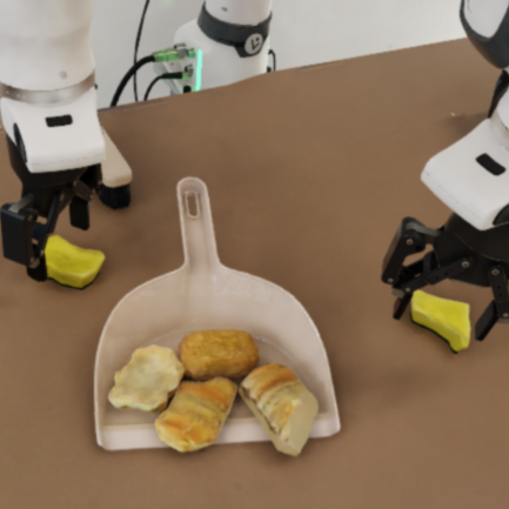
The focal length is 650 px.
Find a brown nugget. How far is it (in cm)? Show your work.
Position in the image: (209, 362)
Edge pixels: (177, 354), (259, 354)
Size in the image = 259 − 177 = 82 px
True size ≈ 8.0 cm
Distance = focal length × true size ÷ size in the image = 650 × 8.0 ÷ 82 = 63.4 cm
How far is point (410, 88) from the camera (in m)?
1.037
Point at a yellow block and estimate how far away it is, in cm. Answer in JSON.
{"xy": [453, 323], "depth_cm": 68.7}
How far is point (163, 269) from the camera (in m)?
0.739
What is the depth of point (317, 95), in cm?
100.4
